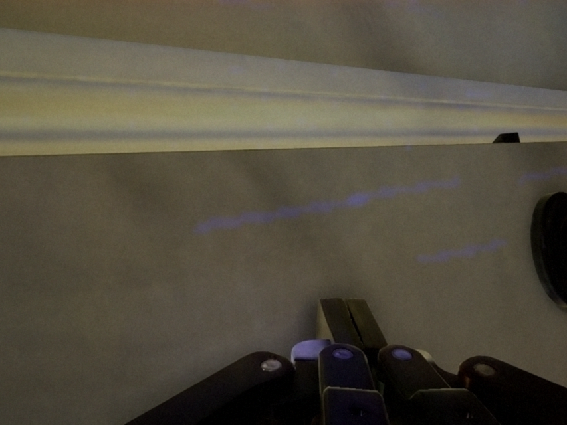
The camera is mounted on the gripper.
| the surface at [482, 142] z-depth | 39.4 centimetres |
| the surface at [153, 198] z-depth | 14.0 centimetres |
| the surface at [500, 268] z-depth | 24.5 centimetres |
| the surface at [236, 191] z-depth | 15.7 centimetres |
